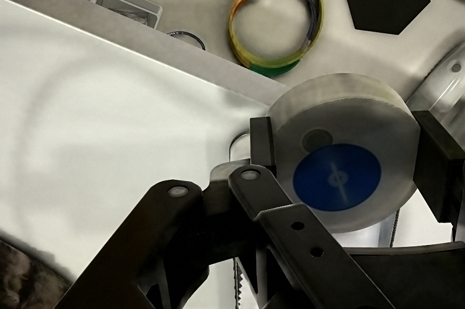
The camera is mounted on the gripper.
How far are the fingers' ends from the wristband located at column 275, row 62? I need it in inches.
7.4
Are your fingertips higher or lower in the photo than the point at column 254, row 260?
higher
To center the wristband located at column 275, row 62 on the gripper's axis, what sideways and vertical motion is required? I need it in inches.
left by 0.4, then down by 1.2
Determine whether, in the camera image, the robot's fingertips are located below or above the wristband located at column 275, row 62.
below
